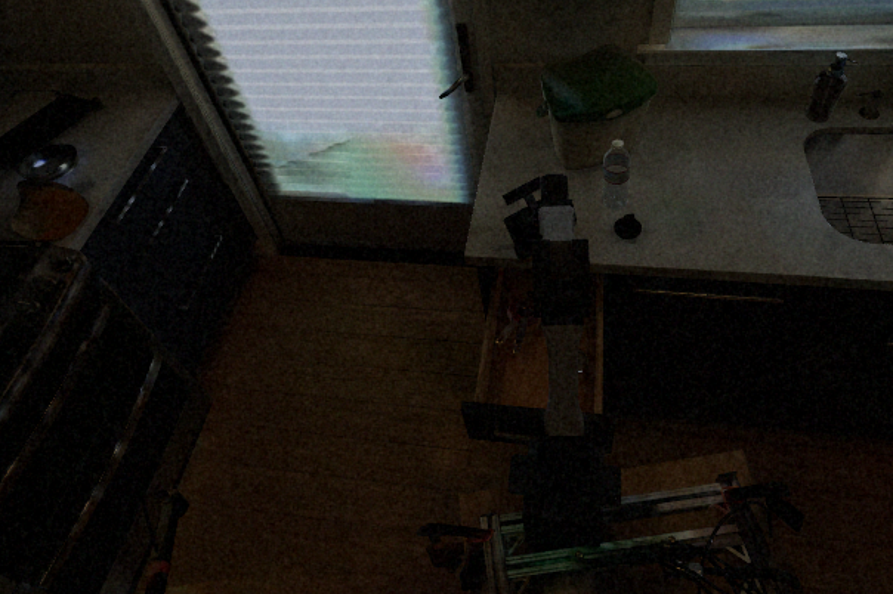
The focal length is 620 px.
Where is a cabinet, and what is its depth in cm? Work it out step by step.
Pixel: (674, 345)
Opposite edges: (609, 338), (768, 355)
Apparent size = √((768 − 609)² + (355 − 338)²) = 160 px
Actual size ≈ 41.2 cm
Depth = focal length × actual size / apparent size = 620 × 41.2 / 160 = 159.7 cm
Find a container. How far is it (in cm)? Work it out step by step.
Pixel: (608, 96)
Opposite edges: (550, 120), (657, 88)
Apparent size = √((657 − 550)² + (120 − 88)²) = 112 px
Actual size ≈ 26.8 cm
Depth = focal length × actual size / apparent size = 620 × 26.8 / 112 = 148.4 cm
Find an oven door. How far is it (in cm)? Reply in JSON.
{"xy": [98, 528], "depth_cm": 173.9}
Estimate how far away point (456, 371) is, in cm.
231.2
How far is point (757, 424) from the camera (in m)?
1.945
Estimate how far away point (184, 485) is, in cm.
214.3
